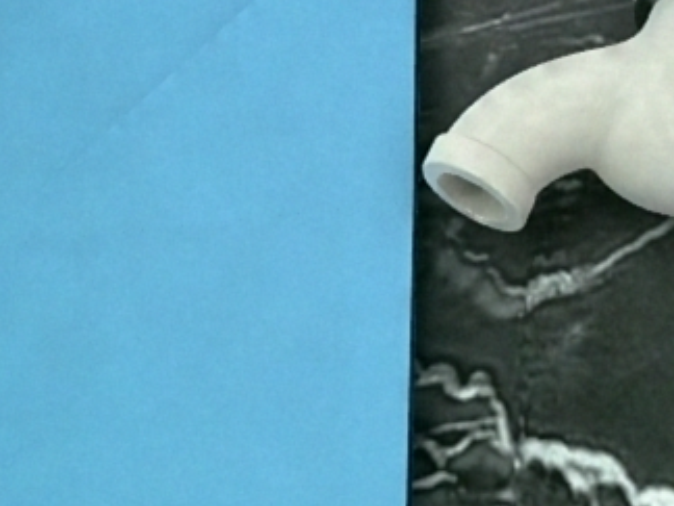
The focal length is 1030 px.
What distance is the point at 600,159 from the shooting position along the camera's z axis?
0.165 meters

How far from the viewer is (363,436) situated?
17.3cm

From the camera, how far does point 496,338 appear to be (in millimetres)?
181

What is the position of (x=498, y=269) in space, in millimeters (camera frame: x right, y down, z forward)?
(30, 3, 188)

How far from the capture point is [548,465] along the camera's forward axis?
0.168m

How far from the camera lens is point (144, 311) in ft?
0.652

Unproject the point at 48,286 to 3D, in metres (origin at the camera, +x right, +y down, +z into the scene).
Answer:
(-0.056, 0.007, 0.209)

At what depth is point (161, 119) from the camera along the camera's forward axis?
21.9 cm

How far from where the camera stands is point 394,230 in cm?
19.0

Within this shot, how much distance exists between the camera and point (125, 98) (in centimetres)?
22.6

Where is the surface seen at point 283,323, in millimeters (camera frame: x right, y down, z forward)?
(-9, 13, 188)

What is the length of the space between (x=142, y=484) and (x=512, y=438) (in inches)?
2.55

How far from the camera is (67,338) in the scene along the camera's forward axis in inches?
7.92

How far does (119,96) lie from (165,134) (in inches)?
0.68
